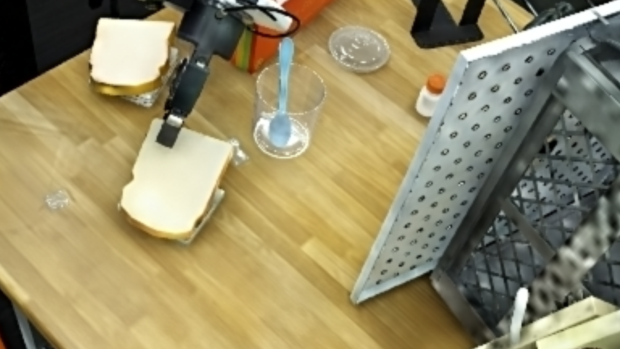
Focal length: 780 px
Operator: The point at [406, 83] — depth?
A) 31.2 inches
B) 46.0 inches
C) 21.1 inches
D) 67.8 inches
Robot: B)
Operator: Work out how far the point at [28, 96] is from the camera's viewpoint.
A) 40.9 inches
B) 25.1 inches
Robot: A)
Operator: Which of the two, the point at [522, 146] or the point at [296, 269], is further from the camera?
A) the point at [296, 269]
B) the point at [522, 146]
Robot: A)
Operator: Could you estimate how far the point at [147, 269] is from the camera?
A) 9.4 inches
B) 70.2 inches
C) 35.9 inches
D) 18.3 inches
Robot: C)
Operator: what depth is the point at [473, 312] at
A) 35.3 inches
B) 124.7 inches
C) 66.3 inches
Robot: A)
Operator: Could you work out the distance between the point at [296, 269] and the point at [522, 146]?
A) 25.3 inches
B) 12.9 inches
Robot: B)
